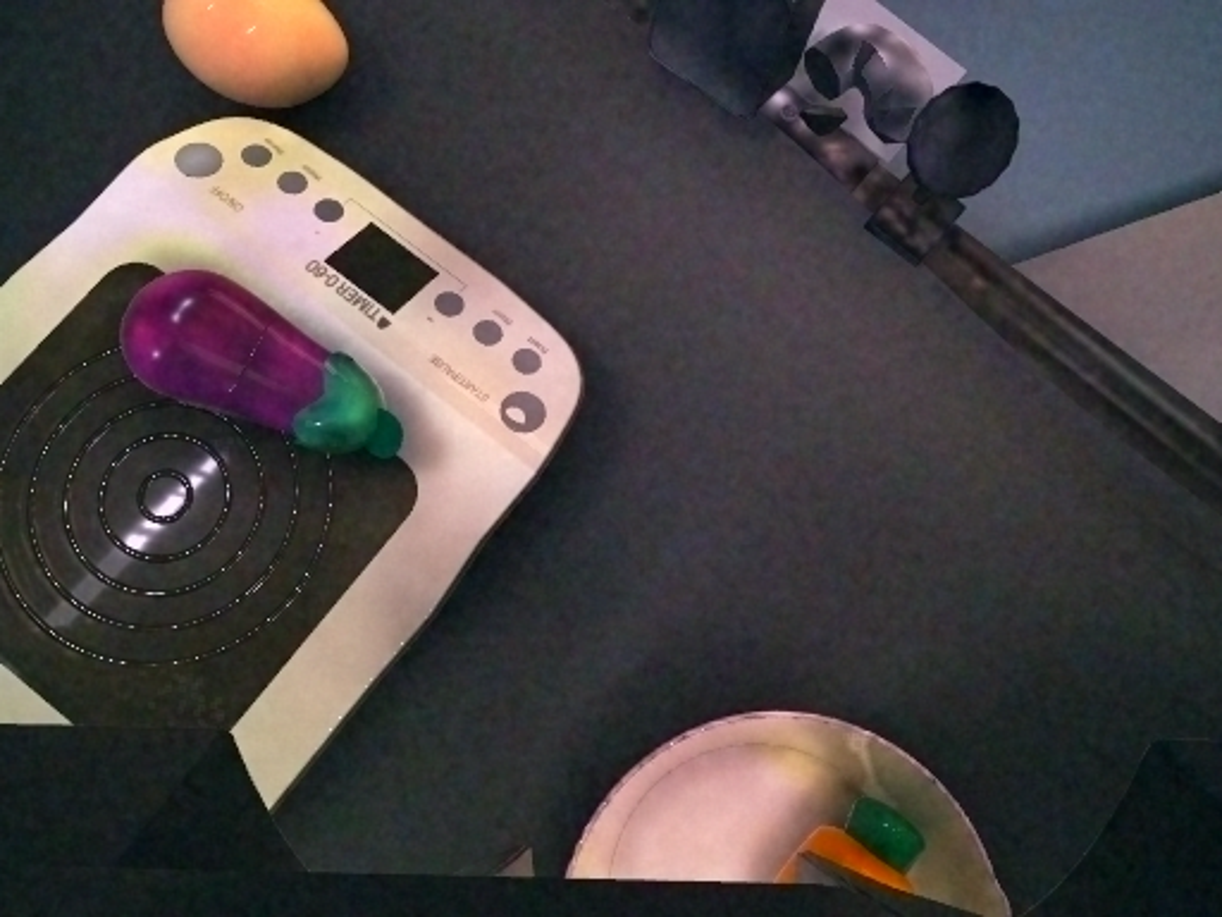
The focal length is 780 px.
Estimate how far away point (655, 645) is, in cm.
25.1
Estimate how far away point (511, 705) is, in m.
0.247
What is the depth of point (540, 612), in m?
0.252
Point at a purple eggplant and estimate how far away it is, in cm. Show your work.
Location: (318, 399)
Edge pixels: (126, 311), (386, 406)
Size in the image = sqrt((386 - 126)^2 + (406 - 311)^2) = 277 px
Real size ≈ 6.8 cm
Distance from the camera = focal length * real size / size in the image = 780 * 6.8 / 277 = 19.1 cm
